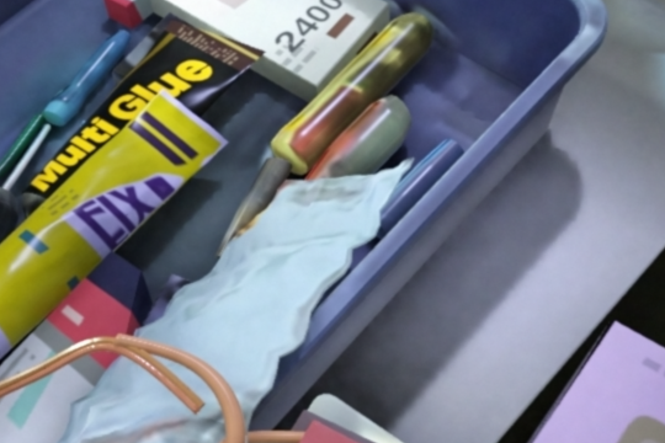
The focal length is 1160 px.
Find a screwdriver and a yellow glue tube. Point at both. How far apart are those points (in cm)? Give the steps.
Screwdriver: at (407, 35), depth ≈ 48.7 cm
Yellow glue tube: at (57, 235), depth ≈ 41.1 cm
Difference across the image ≈ 15.3 cm
Depth difference = 48.7 − 41.1 = 7.6 cm
Straight-line distance = √(difference across the image² + depth difference²) = √(15.3² + 7.6²) = 17.1 cm
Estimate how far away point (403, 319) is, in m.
0.429
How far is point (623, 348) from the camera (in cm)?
36.5
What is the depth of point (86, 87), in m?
0.498
